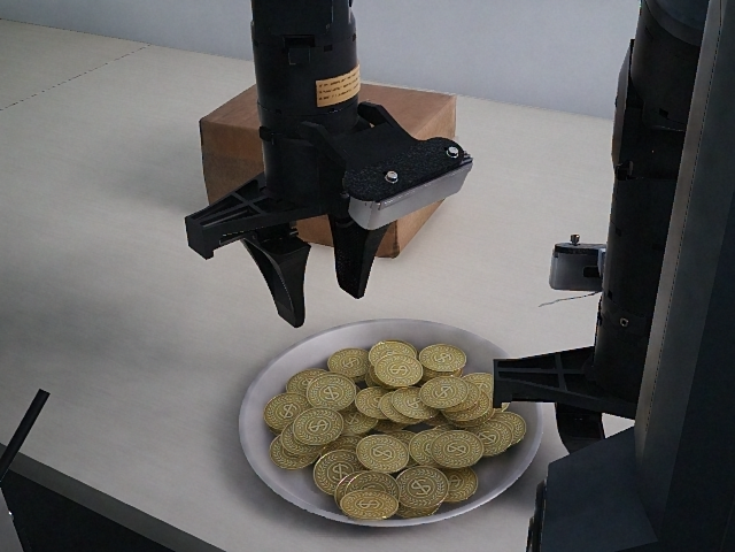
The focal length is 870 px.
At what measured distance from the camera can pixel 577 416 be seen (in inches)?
18.40

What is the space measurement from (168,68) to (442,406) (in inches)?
31.59

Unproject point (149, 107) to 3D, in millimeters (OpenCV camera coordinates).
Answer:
(-274, -212, 1090)

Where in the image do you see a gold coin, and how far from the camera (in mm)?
[378,507], 505 mm

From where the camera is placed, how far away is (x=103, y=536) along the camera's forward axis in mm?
1475

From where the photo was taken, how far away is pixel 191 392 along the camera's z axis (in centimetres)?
62.5

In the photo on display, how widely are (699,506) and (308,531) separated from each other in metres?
0.335

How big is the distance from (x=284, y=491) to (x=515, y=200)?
0.432 meters

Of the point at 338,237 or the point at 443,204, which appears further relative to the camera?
the point at 443,204

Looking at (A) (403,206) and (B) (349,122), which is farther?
(B) (349,122)

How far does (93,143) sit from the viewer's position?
100.5cm

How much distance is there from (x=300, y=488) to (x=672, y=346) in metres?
0.374

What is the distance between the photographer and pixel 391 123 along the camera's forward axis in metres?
0.471

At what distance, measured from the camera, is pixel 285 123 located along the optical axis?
1.544 ft

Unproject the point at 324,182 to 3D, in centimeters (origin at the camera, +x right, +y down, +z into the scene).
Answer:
(-2.4, -5.2, 47.9)

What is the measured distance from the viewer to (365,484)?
53.1 cm

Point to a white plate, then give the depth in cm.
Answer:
(296,489), 53.9 cm

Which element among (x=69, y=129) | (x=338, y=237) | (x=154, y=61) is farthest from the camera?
(x=154, y=61)

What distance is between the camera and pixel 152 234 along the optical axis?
2.693ft
